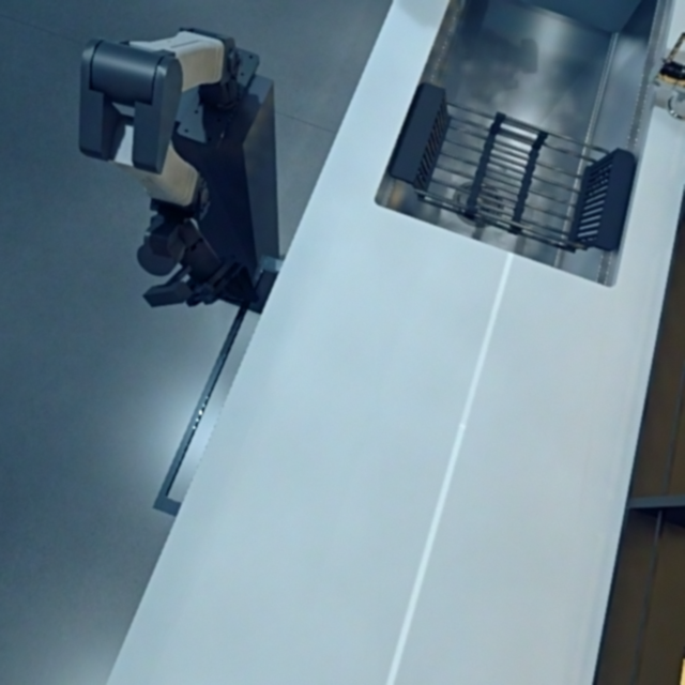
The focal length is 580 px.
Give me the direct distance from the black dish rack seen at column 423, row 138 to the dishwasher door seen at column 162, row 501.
76 cm
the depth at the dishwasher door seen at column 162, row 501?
92 cm
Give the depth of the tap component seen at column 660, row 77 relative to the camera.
100 cm
